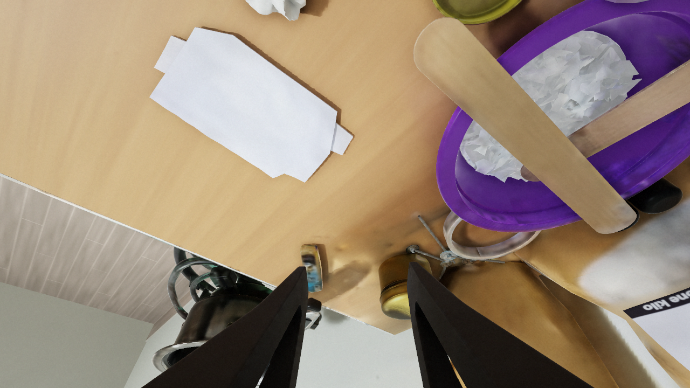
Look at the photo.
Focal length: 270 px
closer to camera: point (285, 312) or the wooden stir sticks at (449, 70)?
point (285, 312)
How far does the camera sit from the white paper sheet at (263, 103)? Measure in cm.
19.8
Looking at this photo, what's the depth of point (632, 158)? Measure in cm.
18.6
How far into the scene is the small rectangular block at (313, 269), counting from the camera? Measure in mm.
326
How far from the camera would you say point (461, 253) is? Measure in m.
0.304
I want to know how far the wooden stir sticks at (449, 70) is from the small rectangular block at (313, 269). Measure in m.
0.260
